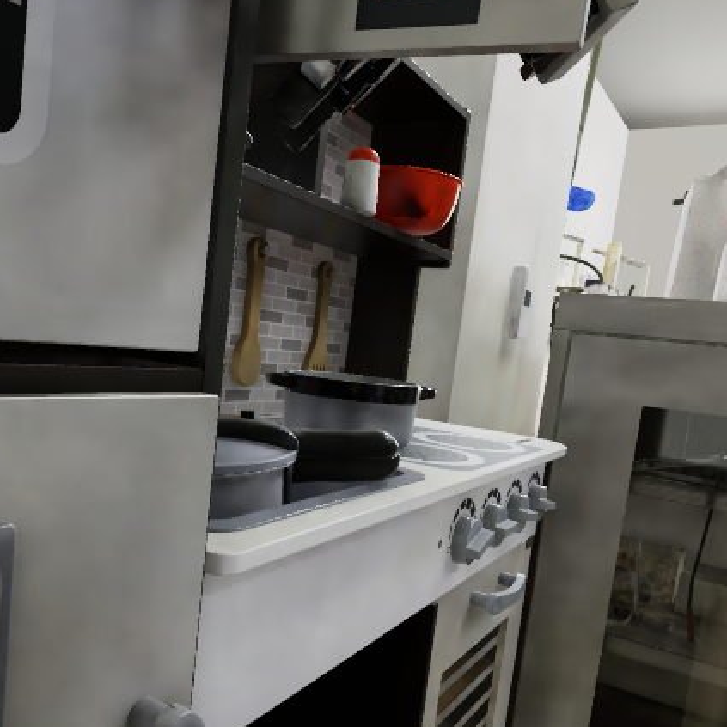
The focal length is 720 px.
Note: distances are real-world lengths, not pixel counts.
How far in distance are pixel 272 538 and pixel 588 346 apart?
91.7 centimetres

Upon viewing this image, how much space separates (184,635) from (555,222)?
139.2cm

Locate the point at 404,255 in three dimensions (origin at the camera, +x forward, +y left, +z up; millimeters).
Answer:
(868, -47, 125)

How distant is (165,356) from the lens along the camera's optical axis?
0.938 ft

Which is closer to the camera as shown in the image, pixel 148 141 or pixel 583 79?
pixel 148 141

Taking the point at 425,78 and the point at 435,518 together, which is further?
the point at 425,78

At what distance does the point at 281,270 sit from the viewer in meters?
0.786

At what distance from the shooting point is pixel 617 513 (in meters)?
1.109

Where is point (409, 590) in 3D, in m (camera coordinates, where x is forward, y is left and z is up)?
(0.507, -0.032, -0.162)

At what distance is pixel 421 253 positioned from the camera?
2.743 ft

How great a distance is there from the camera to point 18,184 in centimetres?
20.1

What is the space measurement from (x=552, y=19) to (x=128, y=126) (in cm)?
15.4

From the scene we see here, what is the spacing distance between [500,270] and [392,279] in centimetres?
40.6

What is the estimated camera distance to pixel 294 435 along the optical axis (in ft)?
1.453

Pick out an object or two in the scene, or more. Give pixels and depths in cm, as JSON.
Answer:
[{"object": "wooden turner", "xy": [318, 361], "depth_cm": 86.1}, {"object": "white container", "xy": [358, 198], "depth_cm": 66.8}]

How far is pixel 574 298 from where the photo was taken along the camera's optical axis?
1.161 meters

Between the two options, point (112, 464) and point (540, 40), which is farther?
point (540, 40)

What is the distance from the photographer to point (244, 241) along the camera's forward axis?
0.726 meters
